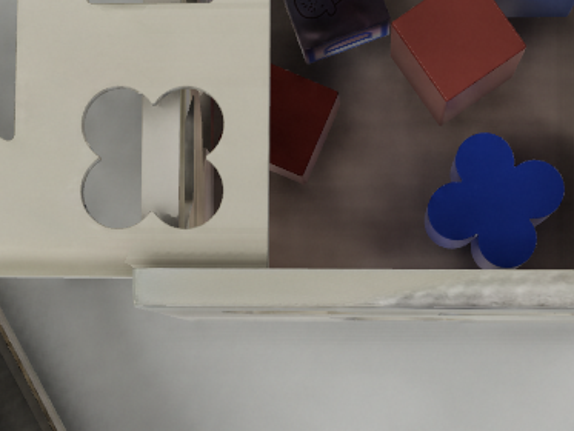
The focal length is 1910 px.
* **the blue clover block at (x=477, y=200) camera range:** 23 inches
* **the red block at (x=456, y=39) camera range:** 23 inches
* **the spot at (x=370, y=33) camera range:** 24 inches
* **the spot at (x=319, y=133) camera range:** 24 inches
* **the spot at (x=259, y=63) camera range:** 20 inches
